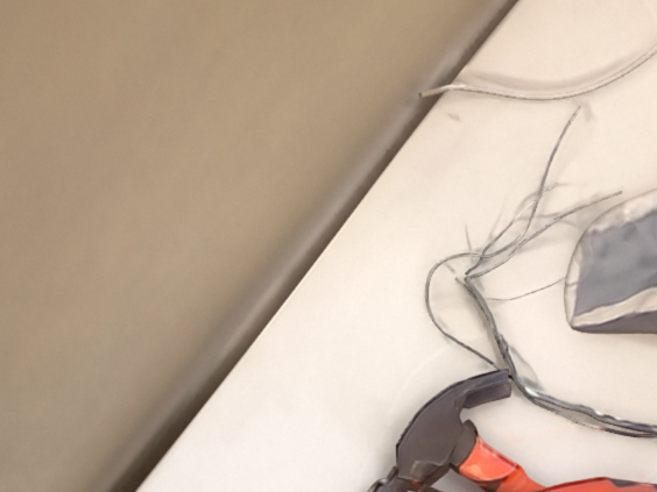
the point at x=619, y=319 distance from viewpoint = 101.2 centimetres
the point at x=601, y=486 distance from viewpoint = 94.1 centimetres
the point at x=437, y=491–the point at x=587, y=291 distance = 15.7 centimetres
